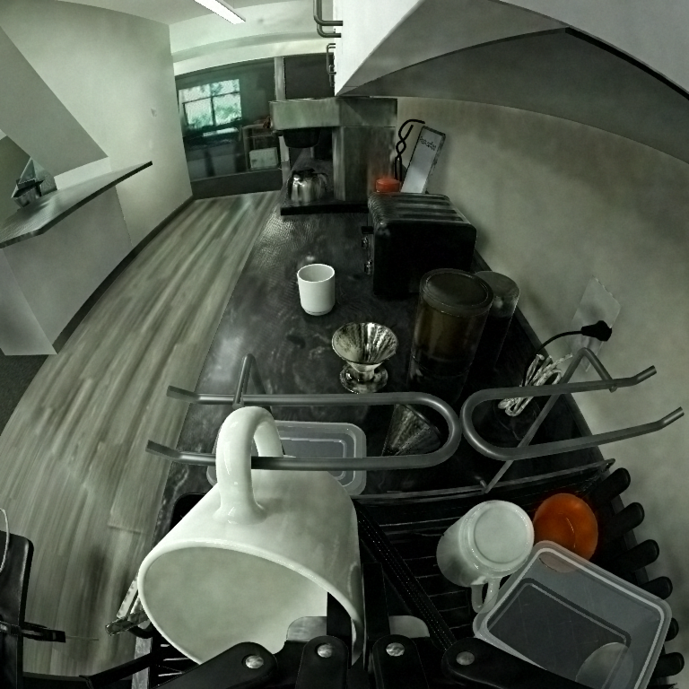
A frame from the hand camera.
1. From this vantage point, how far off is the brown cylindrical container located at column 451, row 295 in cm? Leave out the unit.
42.8
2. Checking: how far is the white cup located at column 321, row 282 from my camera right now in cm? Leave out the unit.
67.2
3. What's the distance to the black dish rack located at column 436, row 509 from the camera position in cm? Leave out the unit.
28.6
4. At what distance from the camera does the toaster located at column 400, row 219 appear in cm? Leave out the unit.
68.0
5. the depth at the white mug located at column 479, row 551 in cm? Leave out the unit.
23.0
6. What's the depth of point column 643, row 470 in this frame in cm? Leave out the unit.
25.9
